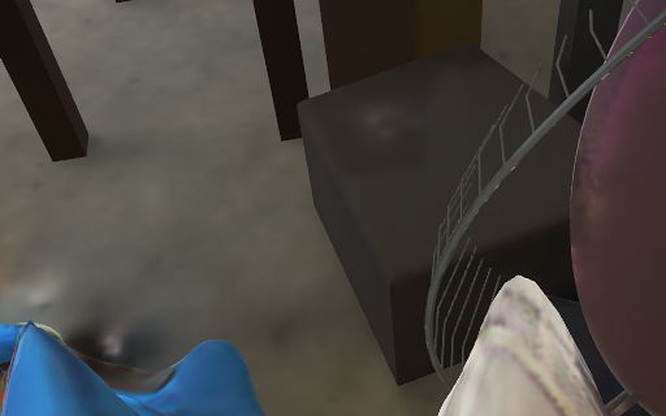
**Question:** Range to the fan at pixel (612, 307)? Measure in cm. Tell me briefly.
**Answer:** From the lens, the fan at pixel (612, 307) is about 27.4 centimeters away.

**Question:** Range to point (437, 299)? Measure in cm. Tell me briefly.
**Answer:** From the lens, point (437, 299) is about 62.6 centimeters away.

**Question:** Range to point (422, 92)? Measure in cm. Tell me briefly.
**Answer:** From the lens, point (422, 92) is about 72.5 centimeters away.

